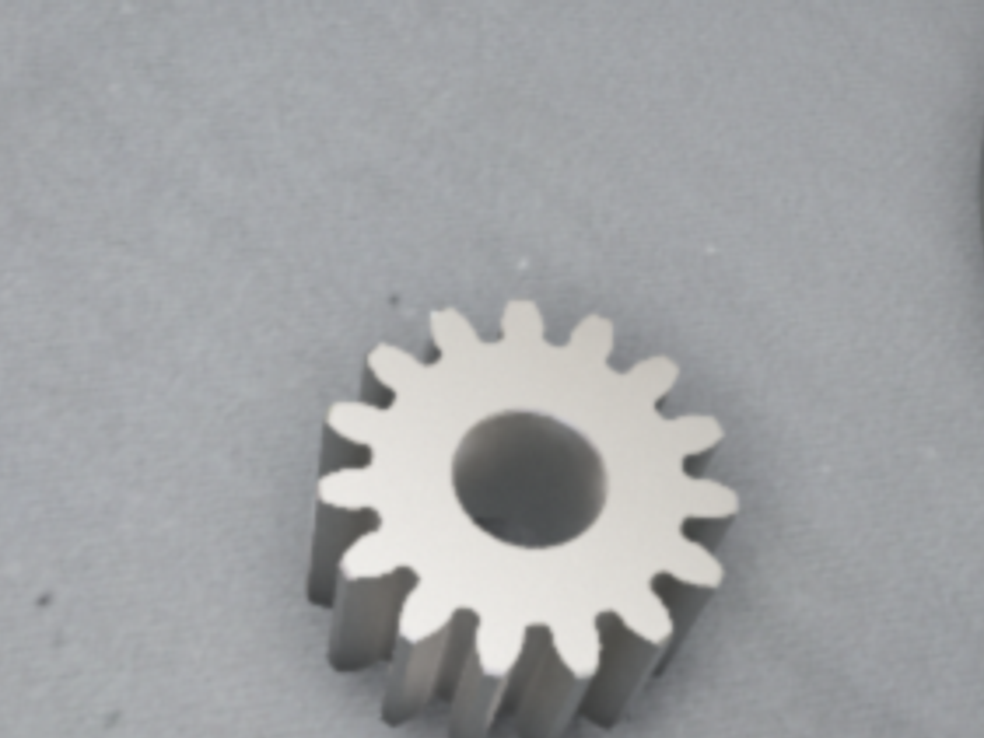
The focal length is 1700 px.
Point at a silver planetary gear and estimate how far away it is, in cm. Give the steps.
Location: (558, 470)
Edge pixels: (326, 411), (682, 641)
Apparent span = √((682 - 326)² + (641 - 411)²) = 424 px
Actual span ≈ 4.2 cm
Distance = focal length × actual span / apparent span = 1700 × 4.2 / 424 = 16.8 cm
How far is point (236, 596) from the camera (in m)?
0.186
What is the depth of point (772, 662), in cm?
19.1
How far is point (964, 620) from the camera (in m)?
0.196
